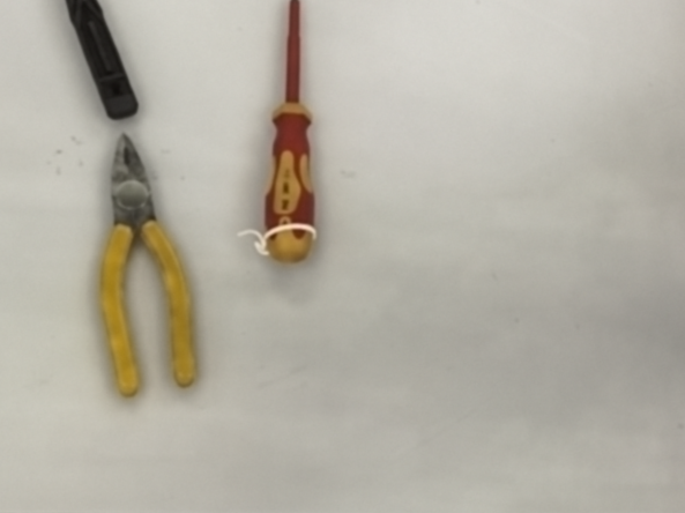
<question>Please report the distance between the lens and the black hammer at (99, 62).</question>
<answer>490 millimeters.</answer>
<question>Which is closest to the camera between the surface at (52, 279) and the surface at (360, 109)?</question>
<answer>The surface at (52, 279).</answer>
<question>How far away does the surface at (10, 262) sit from the point where this was shot?</question>
<answer>455 millimeters.</answer>
<question>Which is further into the scene, the surface at (432, 67) or the surface at (261, 344)?</question>
<answer>The surface at (432, 67).</answer>
<question>In this picture, how far from the camera is the surface at (305, 188)?</question>
<answer>476 millimeters.</answer>
